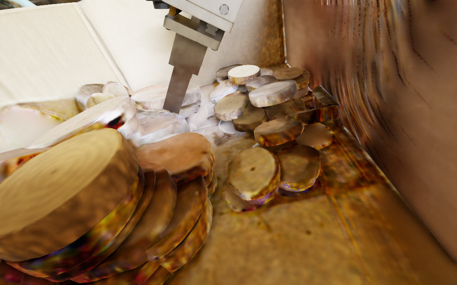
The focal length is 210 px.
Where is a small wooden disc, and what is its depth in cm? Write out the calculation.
Location: (255, 166)
Edges: (228, 180), (280, 167)
Span in the image = √((280 - 228)² + (180 - 167)²) = 54 px
True span ≈ 3.3 cm
Depth = focal length × true span / span in the image = 210 × 3.3 / 54 = 12.8 cm
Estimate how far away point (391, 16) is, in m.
0.100
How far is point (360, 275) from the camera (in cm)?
9.4
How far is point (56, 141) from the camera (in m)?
0.134
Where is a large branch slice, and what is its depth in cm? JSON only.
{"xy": [105, 217], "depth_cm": 8.5}
